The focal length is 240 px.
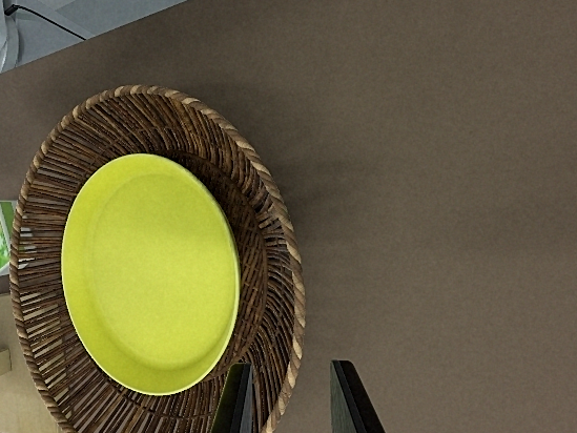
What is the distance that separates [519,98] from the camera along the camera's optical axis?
0.13 m

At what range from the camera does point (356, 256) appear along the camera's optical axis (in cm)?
16.4

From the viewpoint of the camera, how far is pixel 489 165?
0.451 feet

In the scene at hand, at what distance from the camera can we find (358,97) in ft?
0.50

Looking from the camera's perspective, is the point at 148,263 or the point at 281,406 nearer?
the point at 281,406

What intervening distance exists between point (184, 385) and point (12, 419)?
0.29m

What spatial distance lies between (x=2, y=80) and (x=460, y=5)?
0.52m

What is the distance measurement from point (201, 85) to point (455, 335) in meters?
0.26

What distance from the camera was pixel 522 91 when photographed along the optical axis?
0.13 metres

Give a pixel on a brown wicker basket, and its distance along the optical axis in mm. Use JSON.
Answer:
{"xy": [241, 223], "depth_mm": 180}

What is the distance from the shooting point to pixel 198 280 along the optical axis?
7.42 inches

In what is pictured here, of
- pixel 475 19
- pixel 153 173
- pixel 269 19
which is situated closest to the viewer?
pixel 475 19

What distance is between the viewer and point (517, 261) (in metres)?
0.14

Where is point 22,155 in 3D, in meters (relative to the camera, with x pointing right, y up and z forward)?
(-0.341, 0.082, 0.275)

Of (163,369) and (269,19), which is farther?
(163,369)

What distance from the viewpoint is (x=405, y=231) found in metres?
0.15

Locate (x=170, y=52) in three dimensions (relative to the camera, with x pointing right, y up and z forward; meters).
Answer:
(-0.110, 0.154, 0.196)

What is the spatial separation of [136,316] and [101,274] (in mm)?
56

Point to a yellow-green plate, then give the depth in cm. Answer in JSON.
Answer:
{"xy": [157, 256], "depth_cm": 20.0}
